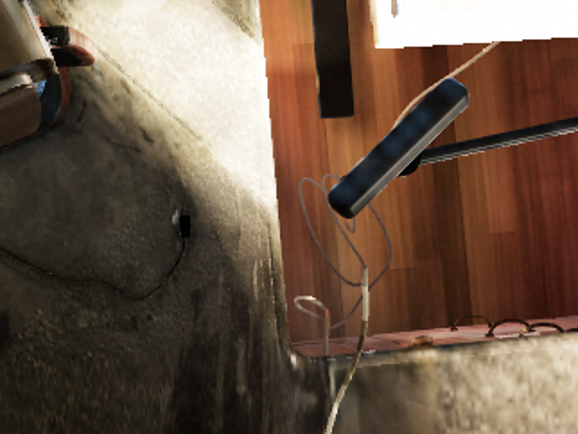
Work out whether the spot at pixel (501, 144) or the spot at pixel (368, 176) is the more distant one.
the spot at pixel (501, 144)
How far away from the viewer does the spot at pixel (51, 31) sit? [metres]
approximately 1.31 metres
If I'm looking through this camera, how far away is the spot at pixel (54, 40)? [metres]
approximately 1.28 metres
Tell me the distance from the camera to the spot at pixel (6, 79). [metres]
approximately 1.18 metres
What's the range from the camera to the spot at pixel (433, 156)? [metres]
approximately 1.24 metres
Now find how far the spot at pixel (54, 40) is from the spot at pixel (501, 144). [metres]
approximately 0.52 metres
